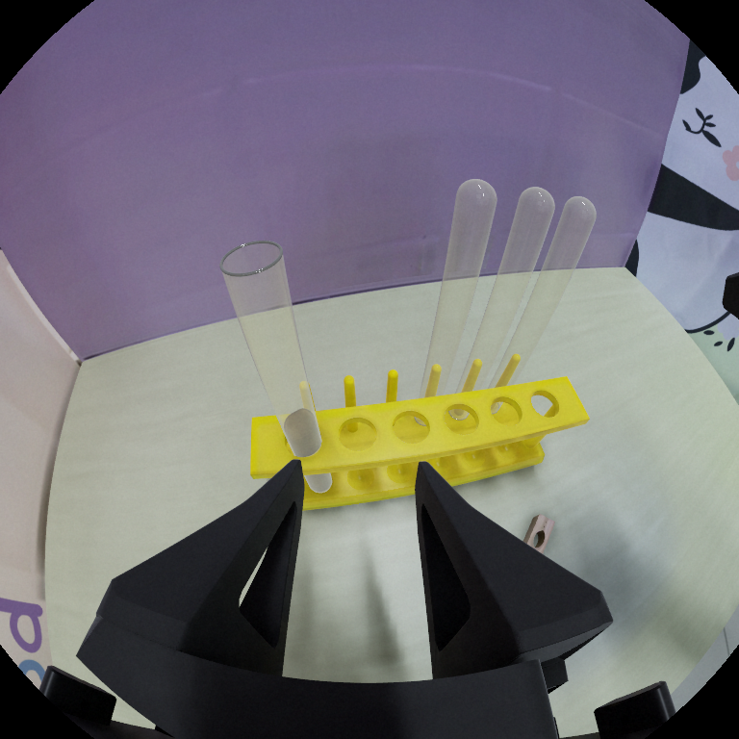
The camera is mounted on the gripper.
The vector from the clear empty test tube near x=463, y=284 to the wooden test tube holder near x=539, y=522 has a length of 8 in.
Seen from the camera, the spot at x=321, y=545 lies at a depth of 9 in.
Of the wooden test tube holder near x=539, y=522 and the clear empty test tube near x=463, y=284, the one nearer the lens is the clear empty test tube.
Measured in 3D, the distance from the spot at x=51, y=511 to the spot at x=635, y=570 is 24 in.
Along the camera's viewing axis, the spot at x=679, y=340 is 15 in out.
